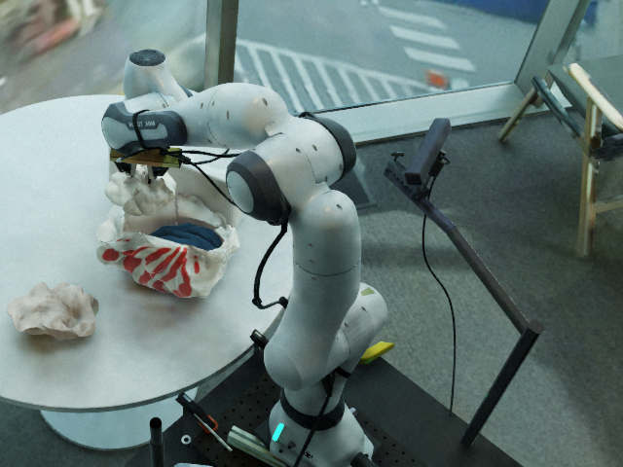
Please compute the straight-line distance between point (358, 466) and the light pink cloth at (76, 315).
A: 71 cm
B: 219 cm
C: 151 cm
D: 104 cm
A

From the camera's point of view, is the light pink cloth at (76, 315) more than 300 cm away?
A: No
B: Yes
A

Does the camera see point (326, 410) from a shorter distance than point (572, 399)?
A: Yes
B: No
A

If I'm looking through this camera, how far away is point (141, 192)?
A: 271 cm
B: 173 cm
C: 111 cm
B

